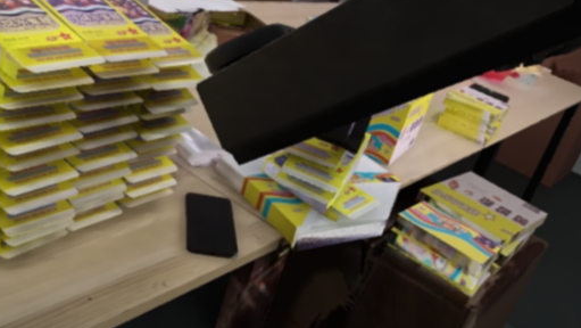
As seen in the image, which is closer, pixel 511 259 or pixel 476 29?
pixel 476 29

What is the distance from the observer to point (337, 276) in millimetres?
1476

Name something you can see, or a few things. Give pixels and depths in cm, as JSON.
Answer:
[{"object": "carton", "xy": [97, 11], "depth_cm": 78.2}, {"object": "flat boxes", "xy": [479, 252], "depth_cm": 130.3}]

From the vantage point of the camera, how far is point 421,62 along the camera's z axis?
431 mm

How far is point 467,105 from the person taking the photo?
173.7 cm

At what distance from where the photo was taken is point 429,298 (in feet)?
4.393

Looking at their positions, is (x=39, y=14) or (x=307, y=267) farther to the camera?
(x=307, y=267)

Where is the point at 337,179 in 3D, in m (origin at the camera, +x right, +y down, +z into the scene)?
(0.074, 0.024, 1.011)

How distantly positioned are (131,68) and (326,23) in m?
0.369

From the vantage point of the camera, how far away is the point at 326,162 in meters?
0.984

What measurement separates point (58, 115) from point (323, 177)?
44.0 cm

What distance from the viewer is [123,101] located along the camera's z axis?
0.785m

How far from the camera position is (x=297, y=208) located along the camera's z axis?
1055mm

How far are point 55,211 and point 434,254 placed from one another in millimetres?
801

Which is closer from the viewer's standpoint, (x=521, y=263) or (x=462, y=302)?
(x=462, y=302)

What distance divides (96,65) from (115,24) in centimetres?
7.2

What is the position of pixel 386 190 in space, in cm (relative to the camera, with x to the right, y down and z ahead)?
(18.3, 5.1, 122.1)

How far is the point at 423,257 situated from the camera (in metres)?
1.328
